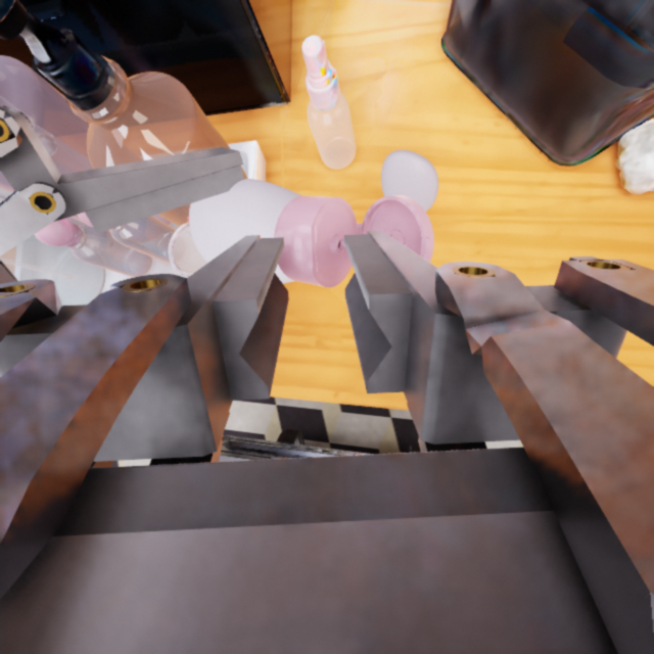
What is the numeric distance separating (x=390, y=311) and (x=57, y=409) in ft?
0.158

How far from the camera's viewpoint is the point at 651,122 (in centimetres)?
24.8

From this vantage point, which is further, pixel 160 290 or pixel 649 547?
pixel 160 290

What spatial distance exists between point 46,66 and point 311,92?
14.5 centimetres

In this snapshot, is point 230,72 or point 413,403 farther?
point 230,72

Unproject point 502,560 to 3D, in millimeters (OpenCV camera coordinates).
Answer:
(9, 12, 18)

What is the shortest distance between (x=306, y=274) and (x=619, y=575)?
0.107 metres

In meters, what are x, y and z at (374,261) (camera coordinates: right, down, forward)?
(0.011, -0.015, 0.079)

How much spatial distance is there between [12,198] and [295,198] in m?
0.082

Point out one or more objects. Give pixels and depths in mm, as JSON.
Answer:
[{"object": "small spray bottle", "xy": [330, 144], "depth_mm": 271}]

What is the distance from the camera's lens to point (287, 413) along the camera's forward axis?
1.063 meters

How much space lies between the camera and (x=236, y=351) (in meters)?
0.062

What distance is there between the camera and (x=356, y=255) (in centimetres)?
8.3

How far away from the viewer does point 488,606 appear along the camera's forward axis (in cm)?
1.6

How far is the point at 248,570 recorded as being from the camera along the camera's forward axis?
1.8cm

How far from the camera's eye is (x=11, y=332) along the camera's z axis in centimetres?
4.6

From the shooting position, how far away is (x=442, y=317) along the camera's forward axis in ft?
0.155

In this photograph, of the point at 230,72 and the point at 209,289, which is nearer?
the point at 209,289
